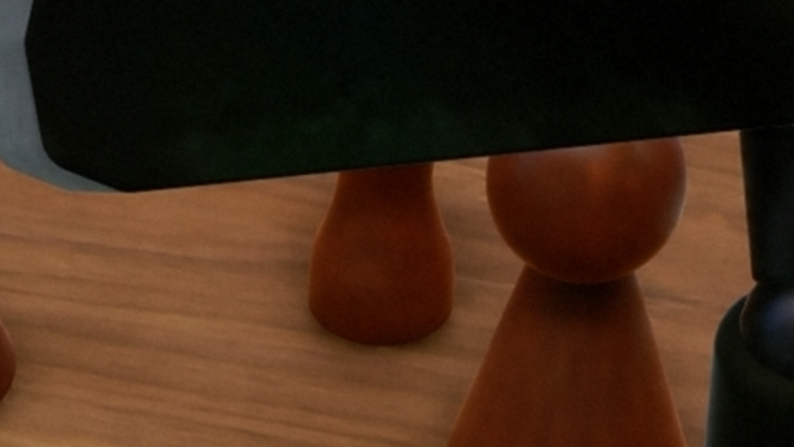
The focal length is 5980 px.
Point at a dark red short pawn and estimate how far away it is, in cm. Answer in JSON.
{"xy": [352, 275], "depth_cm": 98.1}
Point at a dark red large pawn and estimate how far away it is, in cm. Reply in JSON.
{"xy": [540, 387], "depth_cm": 94.2}
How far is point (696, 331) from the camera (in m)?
0.99
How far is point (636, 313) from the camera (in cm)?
94.0
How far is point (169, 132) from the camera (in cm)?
61.0
